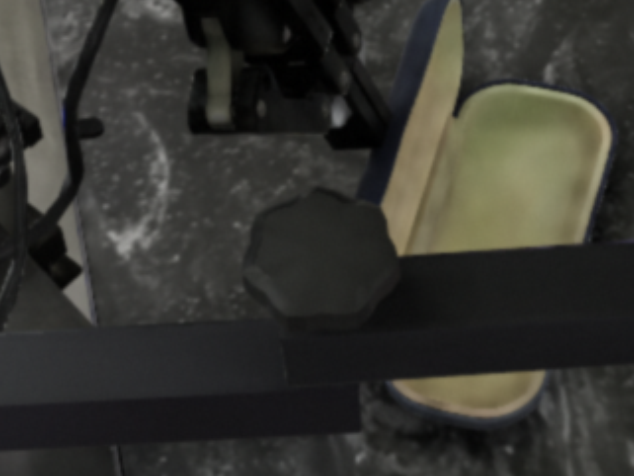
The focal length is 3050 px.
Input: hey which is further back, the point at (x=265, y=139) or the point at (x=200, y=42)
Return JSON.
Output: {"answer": "point at (x=265, y=139)"}
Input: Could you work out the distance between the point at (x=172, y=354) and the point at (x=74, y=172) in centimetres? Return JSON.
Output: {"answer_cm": 33.4}
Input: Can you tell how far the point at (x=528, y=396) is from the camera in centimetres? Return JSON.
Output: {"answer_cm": 113.3}
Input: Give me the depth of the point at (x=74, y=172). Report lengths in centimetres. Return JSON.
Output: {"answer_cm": 100.0}
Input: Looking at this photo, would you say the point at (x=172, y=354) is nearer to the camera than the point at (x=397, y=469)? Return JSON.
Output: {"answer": true}
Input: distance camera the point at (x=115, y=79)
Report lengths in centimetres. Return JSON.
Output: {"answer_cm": 124.5}
